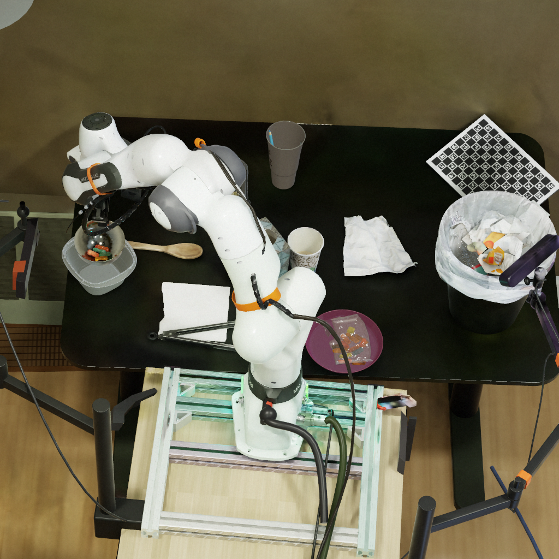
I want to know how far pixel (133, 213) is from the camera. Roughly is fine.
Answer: 4.7 meters
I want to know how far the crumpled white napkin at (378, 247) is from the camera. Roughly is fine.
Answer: 4.7 meters
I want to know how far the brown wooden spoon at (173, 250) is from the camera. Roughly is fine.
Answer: 4.6 meters
